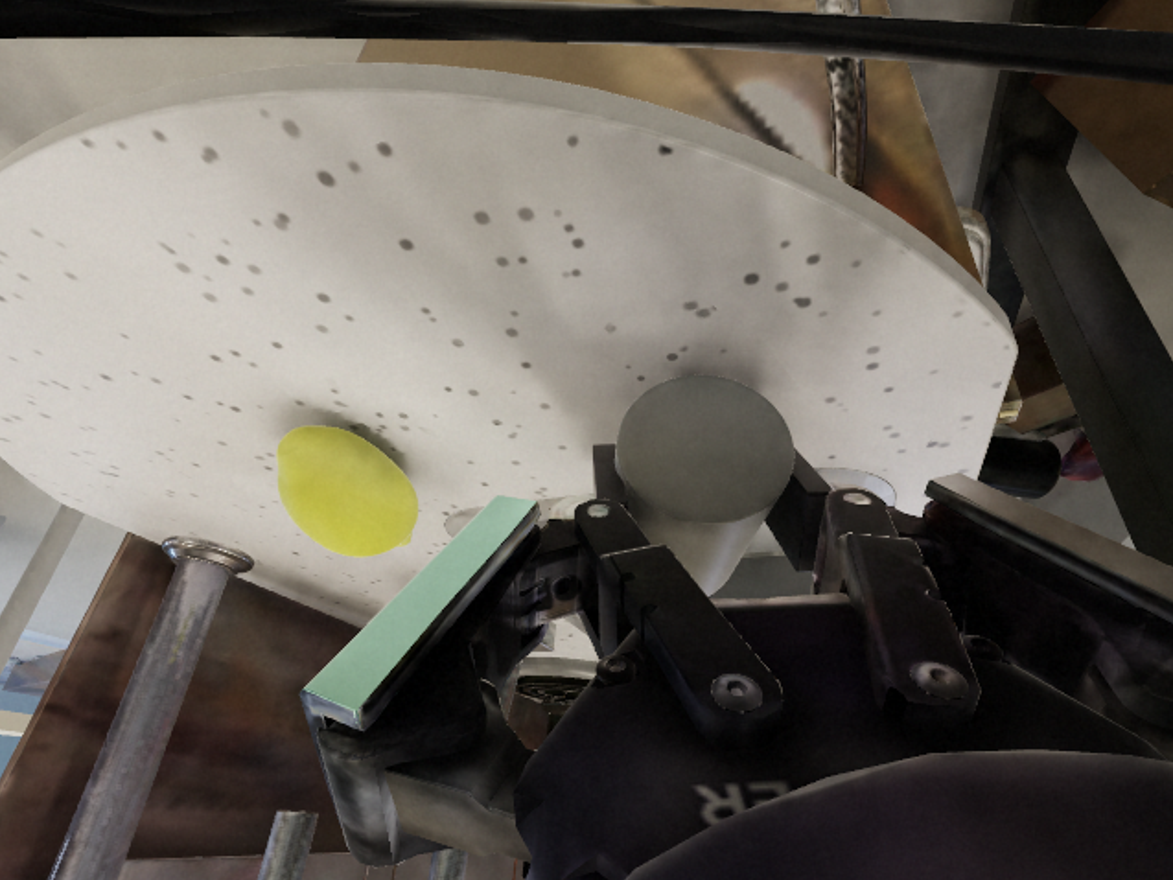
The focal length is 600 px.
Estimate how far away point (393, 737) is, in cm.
7.8
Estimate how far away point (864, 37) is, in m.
0.052
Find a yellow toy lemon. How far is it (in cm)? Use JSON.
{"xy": [352, 521], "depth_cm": 19.7}
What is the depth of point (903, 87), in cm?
26.0
